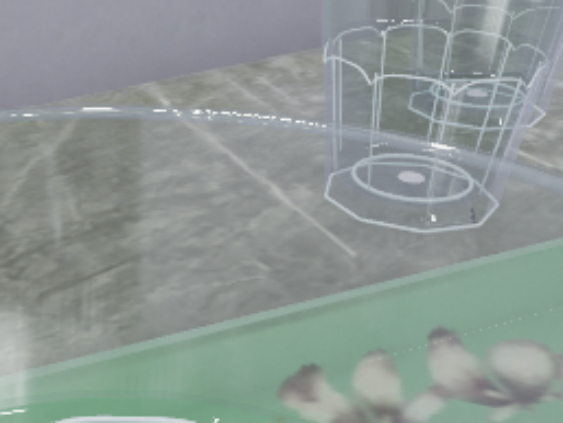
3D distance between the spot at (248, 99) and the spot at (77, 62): 8.7 cm.
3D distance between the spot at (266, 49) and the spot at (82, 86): 12.3 cm.
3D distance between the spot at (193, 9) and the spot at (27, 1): 9.8 cm.
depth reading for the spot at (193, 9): 44.1 cm.
